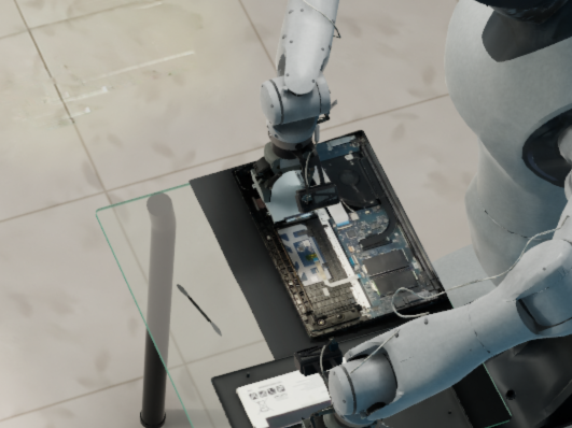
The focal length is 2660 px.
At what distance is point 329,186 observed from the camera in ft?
14.30

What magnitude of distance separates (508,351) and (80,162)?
1059mm

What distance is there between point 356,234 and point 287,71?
35.7 cm

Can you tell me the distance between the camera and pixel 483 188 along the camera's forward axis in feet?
14.12

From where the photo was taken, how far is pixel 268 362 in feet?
14.13

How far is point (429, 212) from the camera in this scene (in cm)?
546.5

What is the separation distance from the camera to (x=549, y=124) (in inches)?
156.00

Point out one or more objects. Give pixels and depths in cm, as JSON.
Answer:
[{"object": "opened laptop internals", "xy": [382, 239], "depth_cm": 445.7}, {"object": "black desk mat", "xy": [228, 205], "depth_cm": 449.8}]

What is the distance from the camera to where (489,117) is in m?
4.02

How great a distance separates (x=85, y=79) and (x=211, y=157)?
1.090 feet

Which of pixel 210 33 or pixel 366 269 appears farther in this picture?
pixel 210 33

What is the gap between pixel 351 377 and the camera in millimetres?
3800

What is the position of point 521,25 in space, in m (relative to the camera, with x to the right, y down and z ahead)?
(0.352, -0.282, 3.961)

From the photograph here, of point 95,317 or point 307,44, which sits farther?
point 95,317

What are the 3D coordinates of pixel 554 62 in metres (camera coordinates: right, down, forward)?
(0.399, -0.225, 3.946)

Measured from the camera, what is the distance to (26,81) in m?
5.60

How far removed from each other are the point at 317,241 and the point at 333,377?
2.194ft
